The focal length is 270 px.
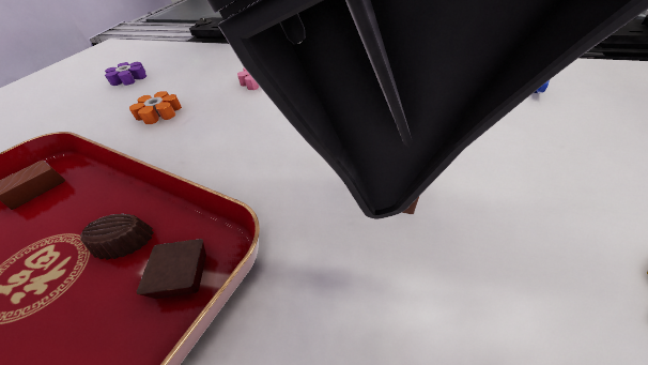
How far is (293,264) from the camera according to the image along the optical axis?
0.544ft

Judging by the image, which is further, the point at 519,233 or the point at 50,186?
the point at 50,186

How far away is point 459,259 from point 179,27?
24.10 inches

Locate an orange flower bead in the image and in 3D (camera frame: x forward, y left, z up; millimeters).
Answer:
[156,106], at (281, 168, 78)

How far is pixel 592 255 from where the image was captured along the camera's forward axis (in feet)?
0.510

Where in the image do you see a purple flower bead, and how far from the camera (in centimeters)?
[130, 73], 35.0 centimeters

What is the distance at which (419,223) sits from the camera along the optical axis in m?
0.179

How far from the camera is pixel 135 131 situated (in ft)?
0.911

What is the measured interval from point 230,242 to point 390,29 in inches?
6.11

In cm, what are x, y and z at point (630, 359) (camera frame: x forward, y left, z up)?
(12.1, -14.0, -8.0)

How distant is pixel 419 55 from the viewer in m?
0.061

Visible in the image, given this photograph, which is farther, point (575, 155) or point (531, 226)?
point (575, 155)

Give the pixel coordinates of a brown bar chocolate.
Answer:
[4,192]

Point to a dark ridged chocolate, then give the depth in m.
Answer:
[106,245], 0.166 m

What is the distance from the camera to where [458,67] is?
6.2cm

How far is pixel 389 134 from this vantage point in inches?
3.05

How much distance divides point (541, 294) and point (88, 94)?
0.478 m

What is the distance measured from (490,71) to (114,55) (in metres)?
0.545

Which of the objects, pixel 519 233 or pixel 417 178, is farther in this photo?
pixel 519 233

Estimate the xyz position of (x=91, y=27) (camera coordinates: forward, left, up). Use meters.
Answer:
(0.499, 0.416, 0.280)

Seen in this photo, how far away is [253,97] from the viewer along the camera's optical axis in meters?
0.310
